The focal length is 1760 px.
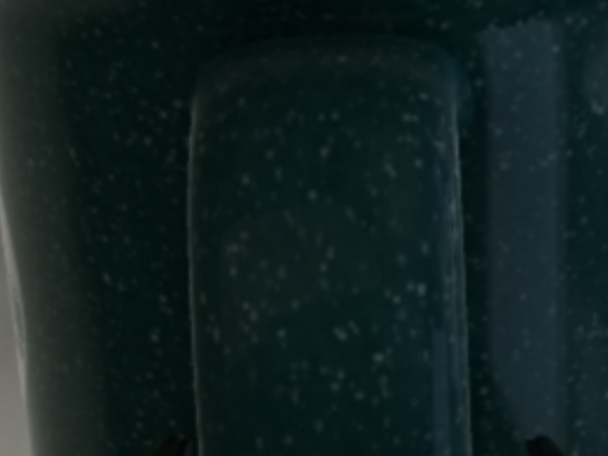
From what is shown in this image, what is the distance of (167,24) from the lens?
0.609ft

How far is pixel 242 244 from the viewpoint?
156 mm

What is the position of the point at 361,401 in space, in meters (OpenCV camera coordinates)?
(0.005, 0.015, 0.156)

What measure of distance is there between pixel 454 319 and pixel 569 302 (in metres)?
0.042

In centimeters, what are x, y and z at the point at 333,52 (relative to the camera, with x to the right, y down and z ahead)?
(0.3, -1.6, 16.7)

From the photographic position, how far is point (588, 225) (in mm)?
194

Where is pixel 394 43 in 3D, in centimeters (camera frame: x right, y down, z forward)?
(0.9, -1.8, 17.0)

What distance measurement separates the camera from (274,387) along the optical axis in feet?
0.513

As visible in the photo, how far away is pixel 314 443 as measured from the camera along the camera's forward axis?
157 millimetres

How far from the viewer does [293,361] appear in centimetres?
15.6

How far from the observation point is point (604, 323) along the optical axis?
19.9 cm

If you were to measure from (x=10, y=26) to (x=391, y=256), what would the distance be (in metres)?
0.068

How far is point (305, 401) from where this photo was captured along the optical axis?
156 millimetres

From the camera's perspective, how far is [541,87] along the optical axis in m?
0.187

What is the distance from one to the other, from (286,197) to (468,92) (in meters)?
0.035
